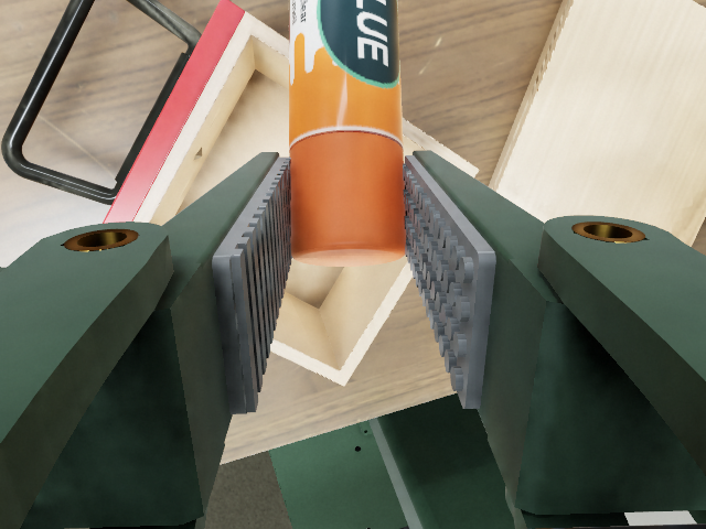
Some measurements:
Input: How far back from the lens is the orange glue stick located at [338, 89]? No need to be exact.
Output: Looking through the camera, the orange glue stick located at [338, 89] is about 11 centimeters away.
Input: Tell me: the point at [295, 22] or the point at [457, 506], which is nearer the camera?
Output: Of the point at [295, 22] and the point at [457, 506], the lower depth value goes to the point at [295, 22].
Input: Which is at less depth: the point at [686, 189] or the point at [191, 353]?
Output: Between the point at [686, 189] and the point at [191, 353], the one more in the foreground is the point at [191, 353].
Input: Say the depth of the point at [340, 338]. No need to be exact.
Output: The depth of the point at [340, 338] is 24 centimeters.
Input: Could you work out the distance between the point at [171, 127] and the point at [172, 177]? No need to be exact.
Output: The segment joining the point at [171, 127] and the point at [172, 177] has a length of 2 centimeters.
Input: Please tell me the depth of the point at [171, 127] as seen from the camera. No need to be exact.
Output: Looking through the camera, the point at [171, 127] is about 19 centimeters away.
